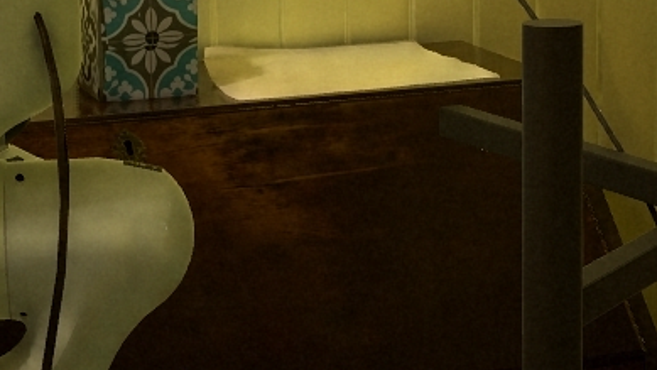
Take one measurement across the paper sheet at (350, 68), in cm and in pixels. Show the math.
Actual size ≈ 30.2 cm
Endpoints: (209, 73), (476, 64)
Size in the image = sqrt((476 - 209)^2 + (73 - 64)^2) = 267 px
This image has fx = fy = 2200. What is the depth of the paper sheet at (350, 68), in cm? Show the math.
Distance from the camera = focal length * actual size / size in the image = 2200 * 30.2 / 267 = 248.8 cm
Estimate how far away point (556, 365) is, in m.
1.16
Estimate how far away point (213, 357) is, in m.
2.11
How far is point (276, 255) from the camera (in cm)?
219.7
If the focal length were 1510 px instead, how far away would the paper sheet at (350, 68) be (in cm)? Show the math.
Distance from the camera = focal length * actual size / size in the image = 1510 * 30.2 / 267 = 170.8 cm
